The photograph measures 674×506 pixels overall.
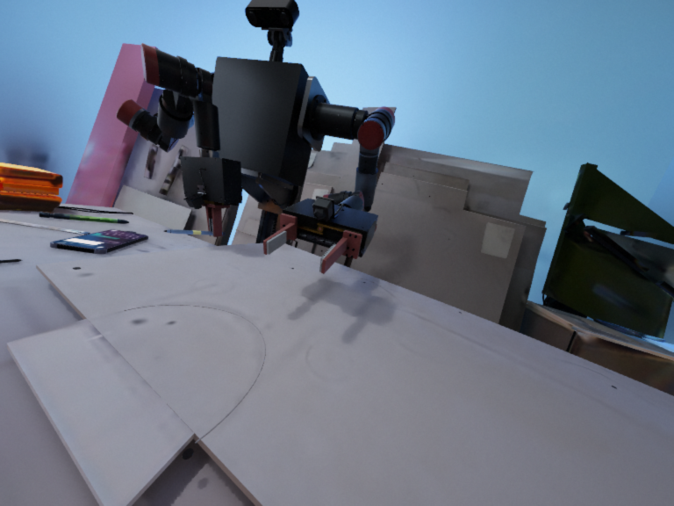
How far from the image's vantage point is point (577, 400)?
274 mm

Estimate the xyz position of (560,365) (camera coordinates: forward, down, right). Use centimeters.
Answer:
(35.8, 19.6, 39.1)

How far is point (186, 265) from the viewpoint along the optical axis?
1.192ft

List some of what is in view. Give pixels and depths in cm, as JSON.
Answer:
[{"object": "black smartphone", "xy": [103, 247], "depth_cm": 40.6}, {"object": "orange-yellow battery charger", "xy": [46, 205], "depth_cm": 52.5}, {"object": "orange-yellow battery pack", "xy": [17, 173], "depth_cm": 47.9}]

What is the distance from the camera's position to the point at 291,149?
0.62m

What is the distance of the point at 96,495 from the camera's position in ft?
0.35

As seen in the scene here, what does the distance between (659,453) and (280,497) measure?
1.328ft

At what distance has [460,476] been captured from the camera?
15.5 cm

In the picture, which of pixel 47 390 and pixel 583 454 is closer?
pixel 47 390

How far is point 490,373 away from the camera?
28.0cm

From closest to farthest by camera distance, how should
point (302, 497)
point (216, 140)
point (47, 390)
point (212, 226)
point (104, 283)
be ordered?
point (302, 497) < point (47, 390) < point (104, 283) < point (216, 140) < point (212, 226)

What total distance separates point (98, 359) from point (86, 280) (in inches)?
6.31

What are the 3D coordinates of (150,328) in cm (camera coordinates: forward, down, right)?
(21.6, 7.9, -19.7)

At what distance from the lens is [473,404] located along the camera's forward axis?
223 mm

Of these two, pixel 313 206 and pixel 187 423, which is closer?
pixel 187 423

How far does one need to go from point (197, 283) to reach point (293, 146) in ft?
1.60

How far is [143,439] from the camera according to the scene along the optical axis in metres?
0.13

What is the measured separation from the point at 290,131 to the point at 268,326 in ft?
1.80
